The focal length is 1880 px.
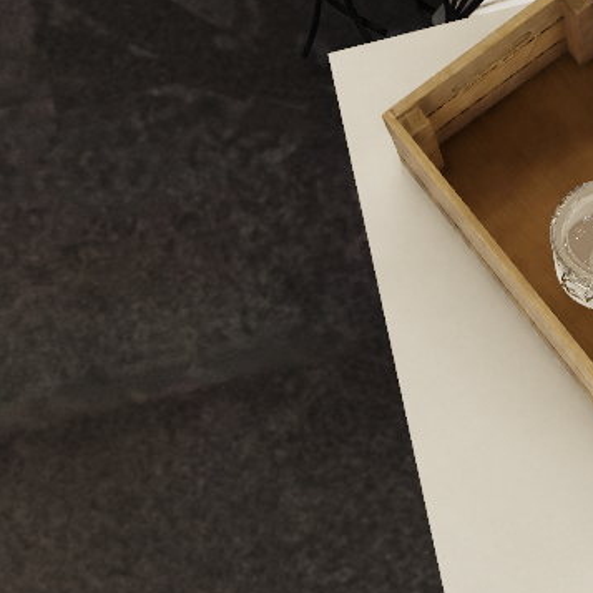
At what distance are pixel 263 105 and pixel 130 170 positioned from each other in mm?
206

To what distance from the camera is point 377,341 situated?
2.50 meters

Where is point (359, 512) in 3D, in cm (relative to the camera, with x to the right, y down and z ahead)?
(8.2, 28.2, 245.0)

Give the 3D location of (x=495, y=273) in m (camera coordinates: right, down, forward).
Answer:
(0.179, -0.021, 1.691)

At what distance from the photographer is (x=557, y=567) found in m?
1.67

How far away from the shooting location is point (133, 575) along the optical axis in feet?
8.14

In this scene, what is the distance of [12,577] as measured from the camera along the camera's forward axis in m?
2.51

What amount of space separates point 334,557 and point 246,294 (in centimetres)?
37.7

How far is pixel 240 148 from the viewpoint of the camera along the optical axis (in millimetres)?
2603

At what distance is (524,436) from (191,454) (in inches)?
34.82

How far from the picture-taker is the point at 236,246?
2569mm

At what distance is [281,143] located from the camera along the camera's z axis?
8.512 feet

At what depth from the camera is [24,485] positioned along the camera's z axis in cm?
253.9
